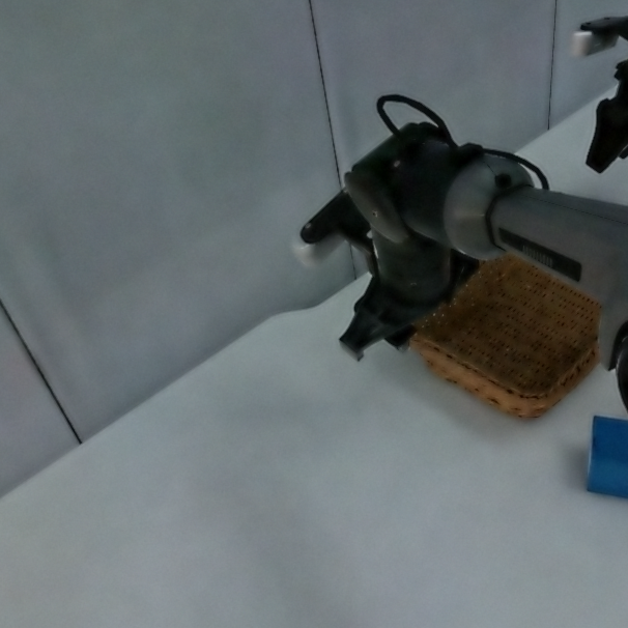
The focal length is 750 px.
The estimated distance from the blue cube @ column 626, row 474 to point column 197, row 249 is 0.467 m.
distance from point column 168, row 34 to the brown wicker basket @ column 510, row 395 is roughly 0.452 m
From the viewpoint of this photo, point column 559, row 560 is 0.654 m away.
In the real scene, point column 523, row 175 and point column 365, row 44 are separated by 0.478 m, point to point.
